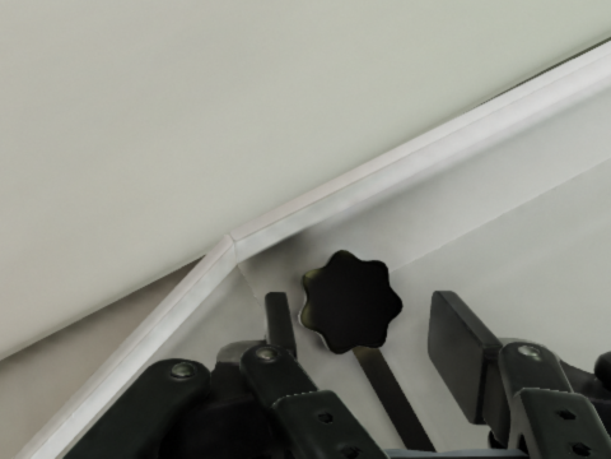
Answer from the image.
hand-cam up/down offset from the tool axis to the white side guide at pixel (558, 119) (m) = up: 0.056
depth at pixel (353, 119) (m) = 0.180
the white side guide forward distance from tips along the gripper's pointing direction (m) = 0.045
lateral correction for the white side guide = right
